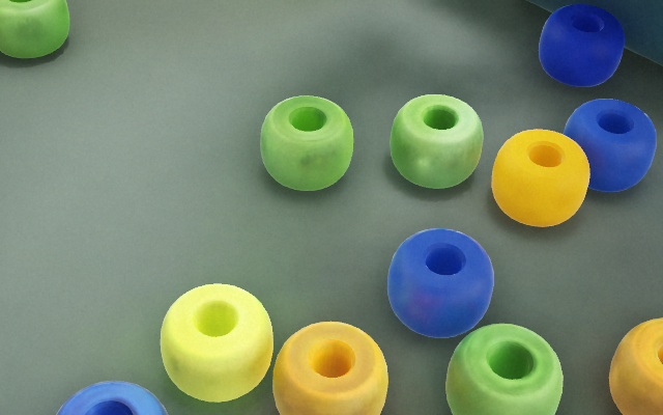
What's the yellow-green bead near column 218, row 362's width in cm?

2.8 cm wide.

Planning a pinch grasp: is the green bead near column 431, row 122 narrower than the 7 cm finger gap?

yes

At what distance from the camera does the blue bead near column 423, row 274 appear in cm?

About 27.7 cm.

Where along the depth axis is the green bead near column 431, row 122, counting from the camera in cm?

Approximately 33.0 cm.

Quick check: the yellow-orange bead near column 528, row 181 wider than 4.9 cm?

no

